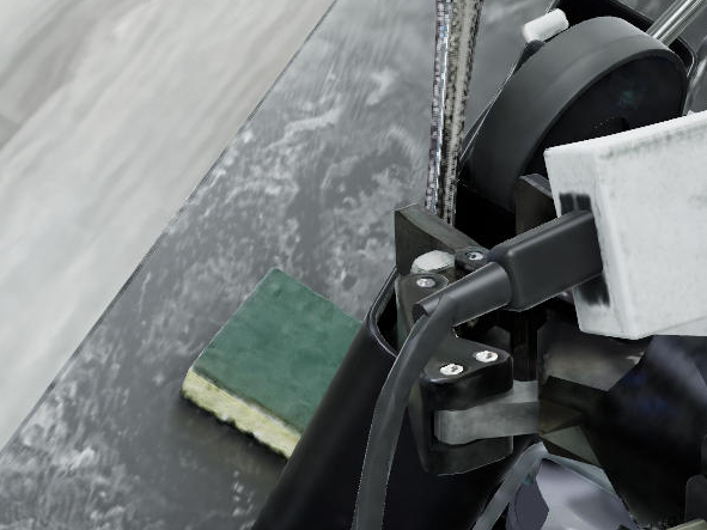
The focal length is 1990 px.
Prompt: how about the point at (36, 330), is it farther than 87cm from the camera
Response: yes

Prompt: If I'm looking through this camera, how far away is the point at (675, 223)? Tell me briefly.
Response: It's 37.5cm away.

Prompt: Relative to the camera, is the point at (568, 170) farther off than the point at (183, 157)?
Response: no

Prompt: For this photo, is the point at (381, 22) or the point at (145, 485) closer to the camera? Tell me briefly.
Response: Going with the point at (145, 485).

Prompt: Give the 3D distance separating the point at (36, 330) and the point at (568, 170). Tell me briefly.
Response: Looks like 169.3cm.

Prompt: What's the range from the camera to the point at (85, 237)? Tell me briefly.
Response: Approximately 216.3cm.

